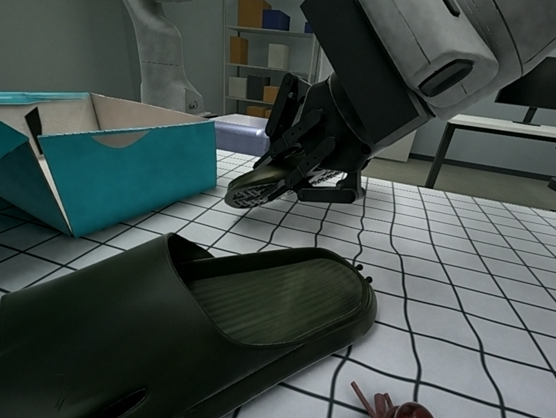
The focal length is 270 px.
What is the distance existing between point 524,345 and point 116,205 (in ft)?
1.279

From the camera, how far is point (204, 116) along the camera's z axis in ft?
2.914

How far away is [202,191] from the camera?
403 mm

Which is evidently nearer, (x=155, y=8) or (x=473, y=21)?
(x=473, y=21)

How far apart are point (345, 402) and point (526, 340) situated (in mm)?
164

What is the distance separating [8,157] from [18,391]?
0.226 m

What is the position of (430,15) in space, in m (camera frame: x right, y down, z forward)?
(0.065, -0.082, 0.116)

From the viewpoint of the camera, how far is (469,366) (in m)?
0.177

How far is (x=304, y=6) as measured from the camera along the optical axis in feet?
0.513

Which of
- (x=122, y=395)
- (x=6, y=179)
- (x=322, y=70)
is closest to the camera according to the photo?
(x=122, y=395)

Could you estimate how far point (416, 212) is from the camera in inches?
16.03

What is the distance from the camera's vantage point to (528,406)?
157mm

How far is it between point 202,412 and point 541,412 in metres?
0.199

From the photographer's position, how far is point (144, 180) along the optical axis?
1.039 ft

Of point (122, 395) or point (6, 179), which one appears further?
point (6, 179)

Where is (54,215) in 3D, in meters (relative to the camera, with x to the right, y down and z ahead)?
(-0.212, 0.007, 0.270)

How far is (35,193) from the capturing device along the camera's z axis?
0.872ft
